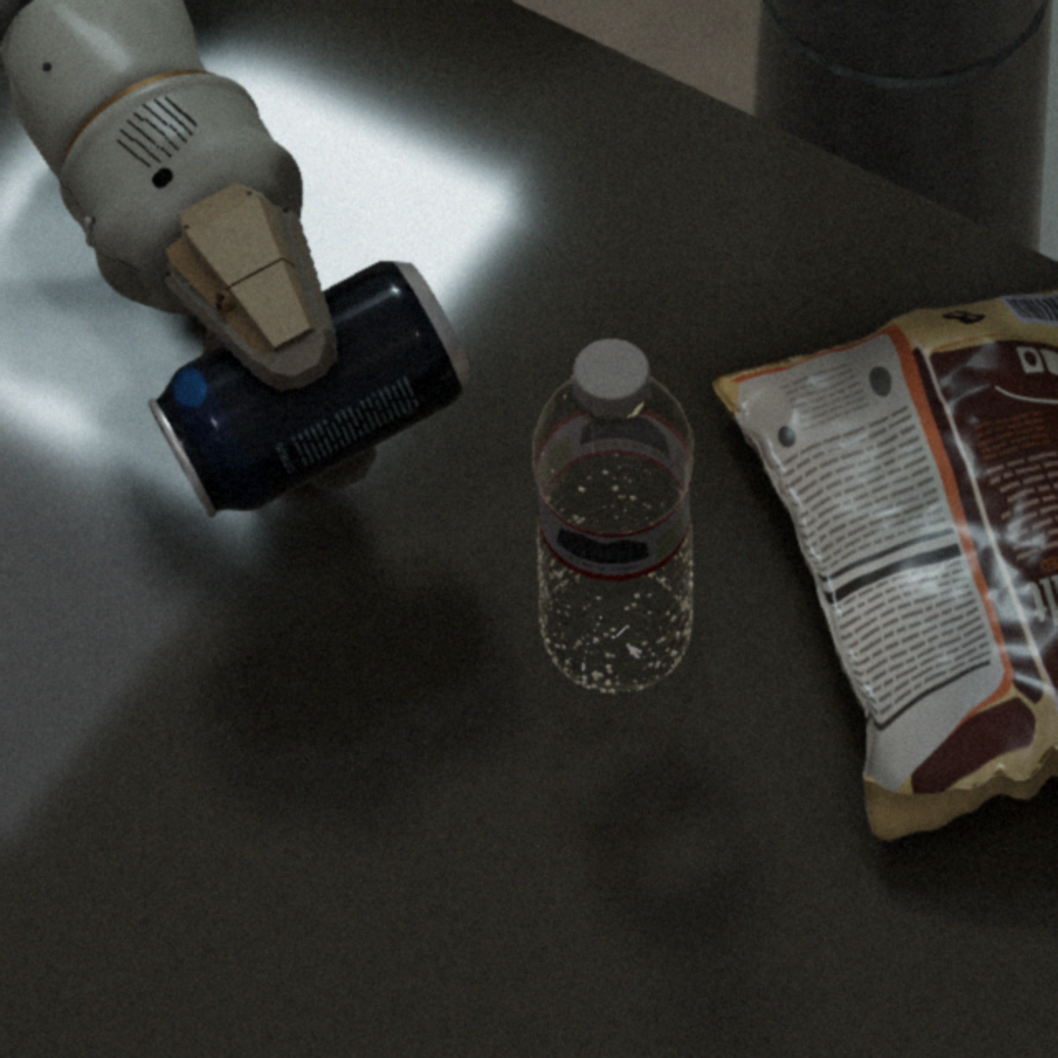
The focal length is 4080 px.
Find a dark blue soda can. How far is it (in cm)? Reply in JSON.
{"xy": [384, 351], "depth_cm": 163.8}
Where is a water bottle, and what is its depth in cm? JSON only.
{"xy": [619, 633], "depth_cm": 165.2}
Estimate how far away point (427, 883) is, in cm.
166.2
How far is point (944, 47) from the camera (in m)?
2.108
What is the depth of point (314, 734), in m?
1.701
